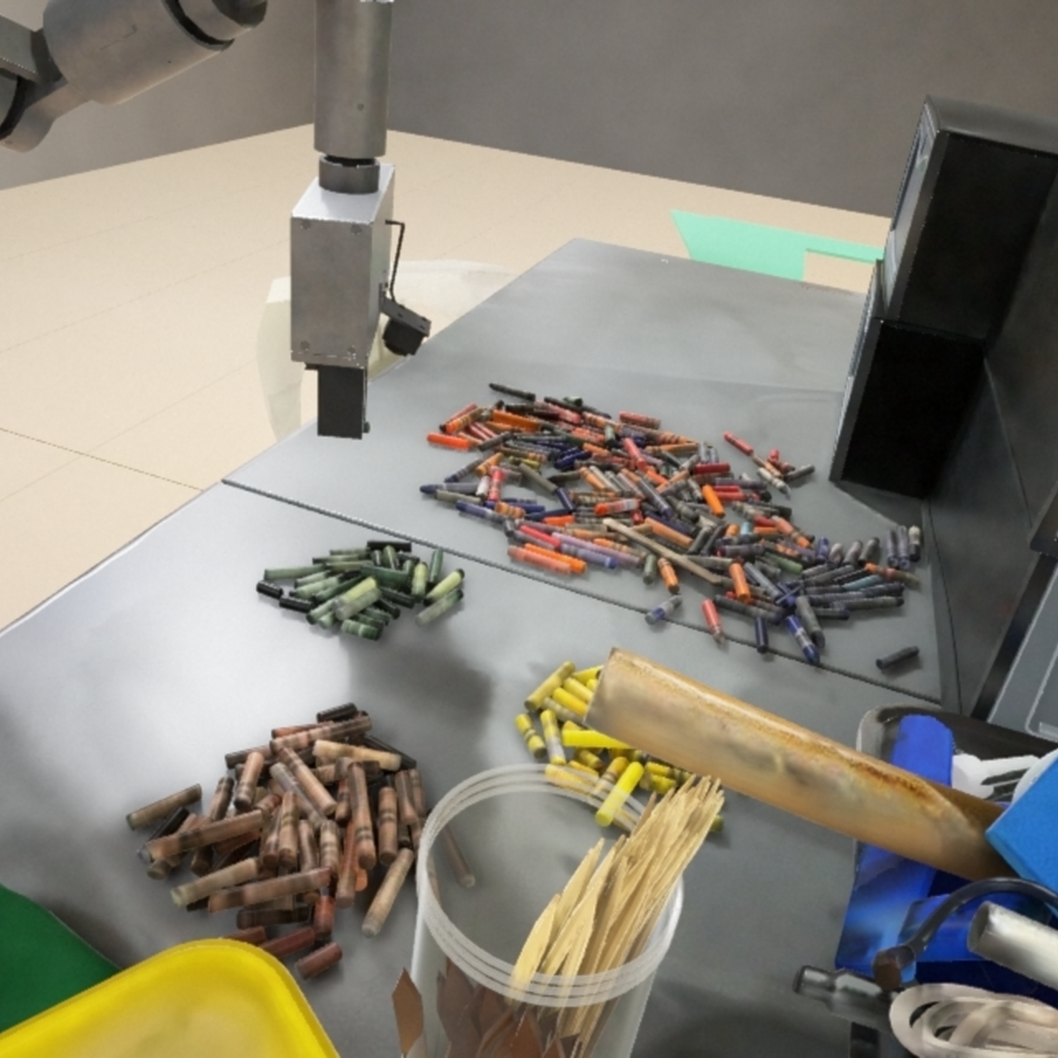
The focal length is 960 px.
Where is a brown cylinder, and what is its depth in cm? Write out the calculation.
Position in the image: (691, 729)
Edge pixels: (794, 814), (826, 737)
Apparent size = sqrt((826 - 794)^2 + (814 - 737)^2) = 83 px
Actual size ≈ 3.4 cm
Depth = focal length * actual size / apparent size = 960 * 3.4 / 83 = 39.3 cm
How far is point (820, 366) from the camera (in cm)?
110.3
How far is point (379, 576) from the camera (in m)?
0.631
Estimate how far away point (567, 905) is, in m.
0.199
